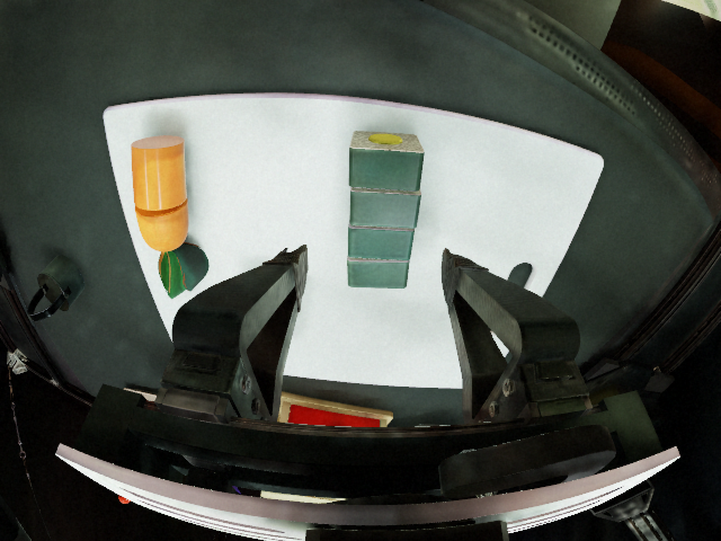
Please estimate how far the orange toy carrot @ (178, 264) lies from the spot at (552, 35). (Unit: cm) Roughly 29.9cm.
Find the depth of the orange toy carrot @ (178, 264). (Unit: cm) Roughly 21.6cm.
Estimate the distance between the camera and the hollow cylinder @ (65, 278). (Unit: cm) Roughly 24.3cm.
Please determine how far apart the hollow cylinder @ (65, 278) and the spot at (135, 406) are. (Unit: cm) Roughly 31.8cm.
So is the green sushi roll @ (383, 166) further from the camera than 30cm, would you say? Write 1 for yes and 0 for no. 0
